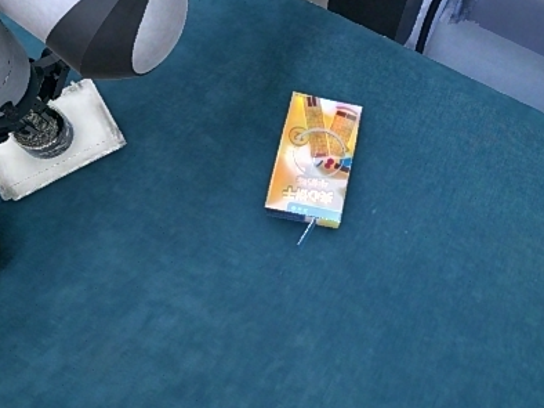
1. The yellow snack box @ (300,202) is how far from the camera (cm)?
58.7 cm
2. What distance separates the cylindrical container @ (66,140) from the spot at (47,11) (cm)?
32.2 cm
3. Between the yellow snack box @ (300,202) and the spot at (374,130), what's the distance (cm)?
14.4 cm
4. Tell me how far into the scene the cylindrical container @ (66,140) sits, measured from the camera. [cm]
62.8 cm
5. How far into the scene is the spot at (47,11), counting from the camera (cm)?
32.4 cm
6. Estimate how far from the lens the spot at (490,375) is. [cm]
55.4 cm
